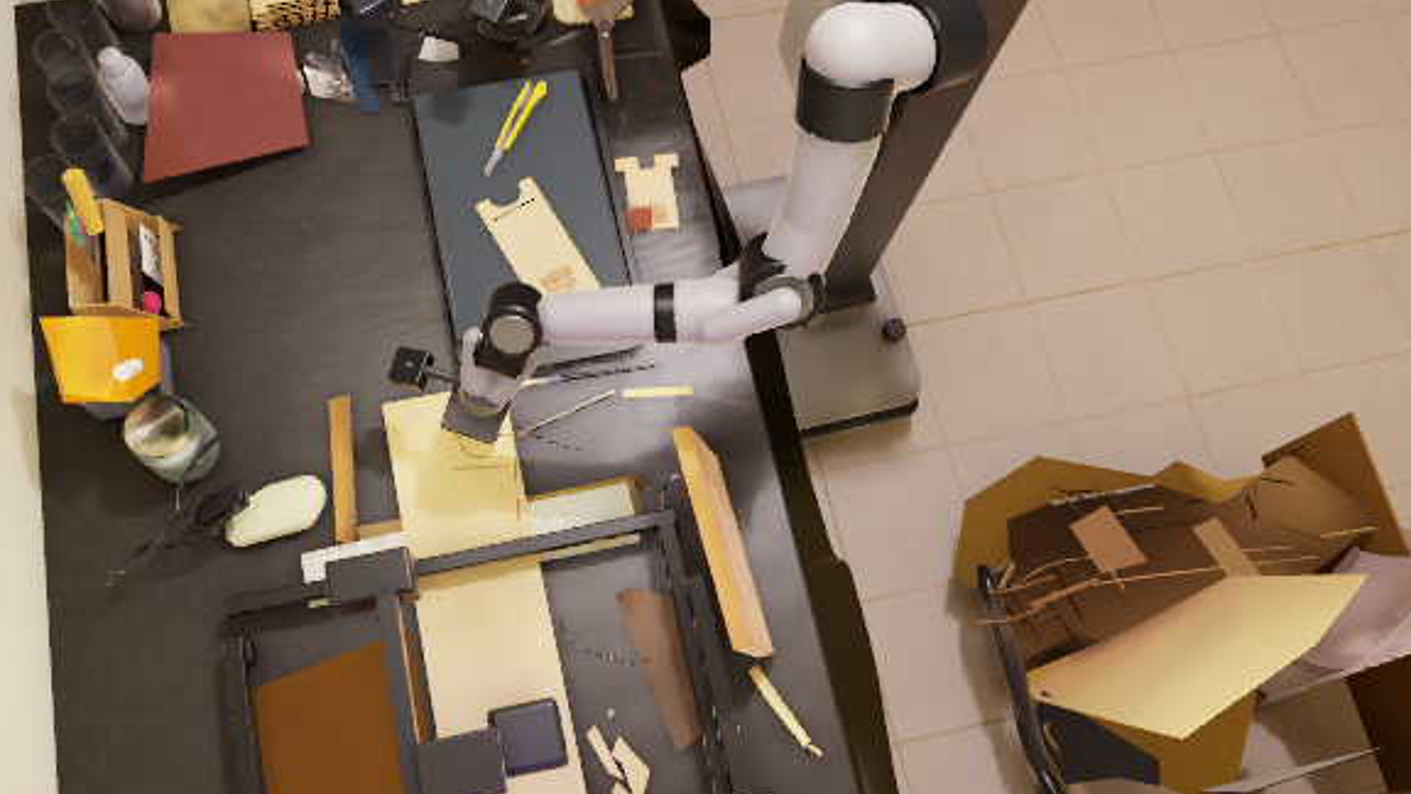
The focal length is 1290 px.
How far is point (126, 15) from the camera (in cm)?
174.4
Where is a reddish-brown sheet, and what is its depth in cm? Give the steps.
Location: (221, 89)
Opposite edges: (146, 109), (298, 86)
Size in the image = sqrt((298 - 146)^2 + (109 - 86)^2) = 154 px
True size: about 19.7 cm
Distance from the camera = focal length * true size / size in the image = 1290 * 19.7 / 154 = 165.0 cm
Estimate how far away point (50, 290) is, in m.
1.659
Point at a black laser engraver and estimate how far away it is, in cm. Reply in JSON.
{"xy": [518, 731], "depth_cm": 141.3}
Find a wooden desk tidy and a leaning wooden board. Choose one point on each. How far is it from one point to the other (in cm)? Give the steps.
Wooden desk tidy: pixel (118, 273), depth: about 156.5 cm
Leaning wooden board: pixel (711, 498), depth: about 143.9 cm
Difference in the image plane: about 75.6 cm
Depth difference = 156.5 - 143.9 = 12.6 cm
Distance = sqrt(difference in the image plane^2 + depth difference^2) = sqrt(75.6^2 + 12.6^2) = 76.6 cm
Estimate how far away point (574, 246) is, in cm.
168.3
